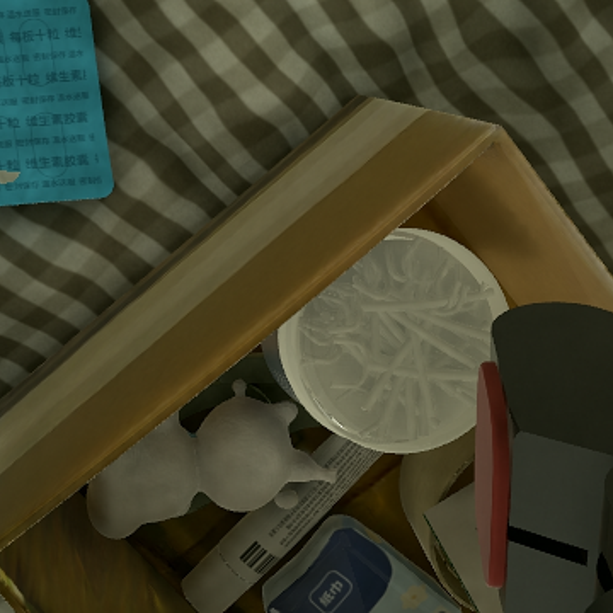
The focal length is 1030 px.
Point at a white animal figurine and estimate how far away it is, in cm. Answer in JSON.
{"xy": [240, 474], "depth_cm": 33.5}
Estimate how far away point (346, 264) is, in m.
0.26
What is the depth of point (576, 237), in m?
0.27
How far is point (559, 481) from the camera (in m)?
0.15
